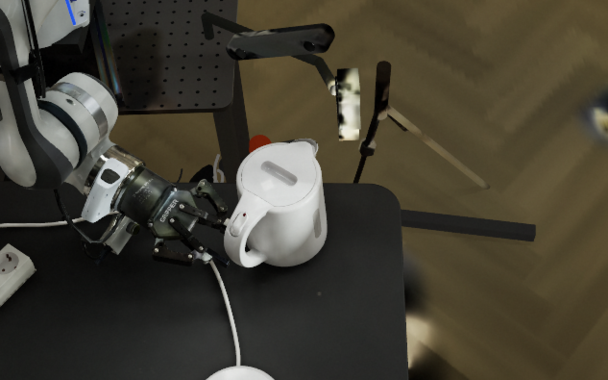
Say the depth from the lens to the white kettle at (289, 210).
107.1 centimeters
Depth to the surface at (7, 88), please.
90.3 centimeters
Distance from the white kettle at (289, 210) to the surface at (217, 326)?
21.8 centimeters
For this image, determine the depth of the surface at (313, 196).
108.3 centimeters
